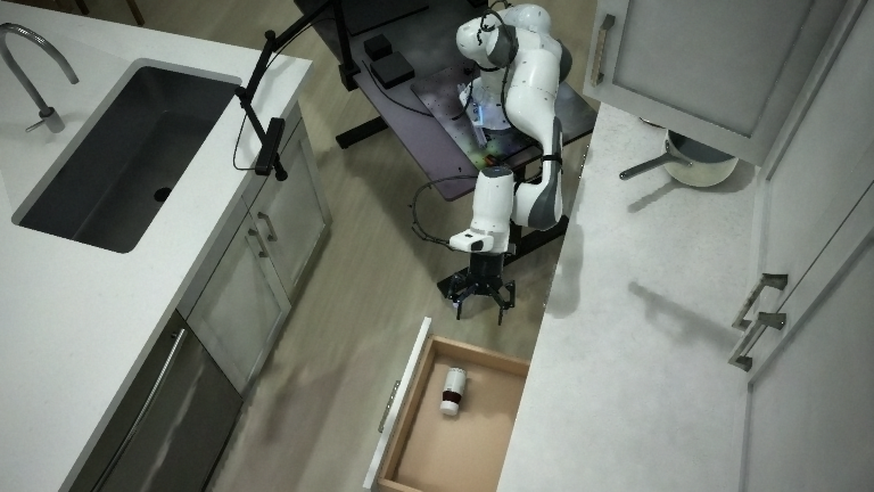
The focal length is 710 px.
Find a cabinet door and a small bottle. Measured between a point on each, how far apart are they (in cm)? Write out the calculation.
Cabinet door: at (293, 244), depth ≈ 268.6 cm
Small bottle: at (454, 384), depth ≈ 181.3 cm
Gap in the image plane ≈ 68.9 cm
Depth gap = 268.6 - 181.3 = 87.3 cm
Total distance = √(gap in the image plane² + depth gap²) = √(68.9² + 87.3²) = 111.2 cm
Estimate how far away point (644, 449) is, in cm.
155.9
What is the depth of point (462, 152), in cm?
228.9
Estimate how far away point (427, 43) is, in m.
2.589
